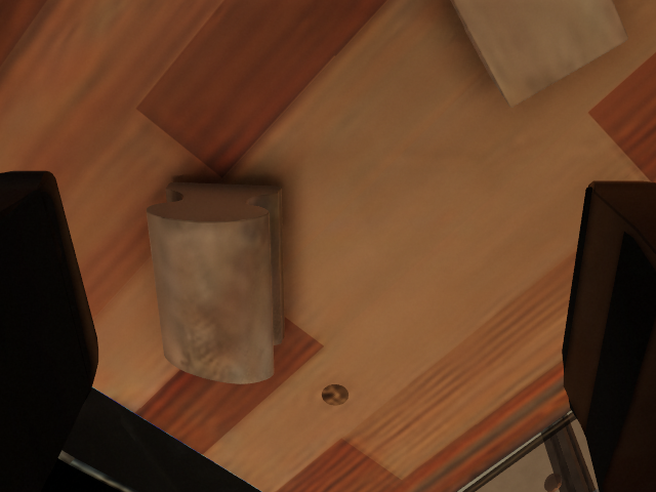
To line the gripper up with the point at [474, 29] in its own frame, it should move 2.6 centimetres to the right and 1.1 centimetres up.
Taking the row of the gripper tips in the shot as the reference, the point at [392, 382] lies below it.
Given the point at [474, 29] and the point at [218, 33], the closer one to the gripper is the point at [474, 29].
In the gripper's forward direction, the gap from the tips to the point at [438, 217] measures 11.6 centimetres.
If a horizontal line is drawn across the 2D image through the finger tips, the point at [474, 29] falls above it.
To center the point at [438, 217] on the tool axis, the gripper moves 2.2 centimetres to the right and 4.8 centimetres down.
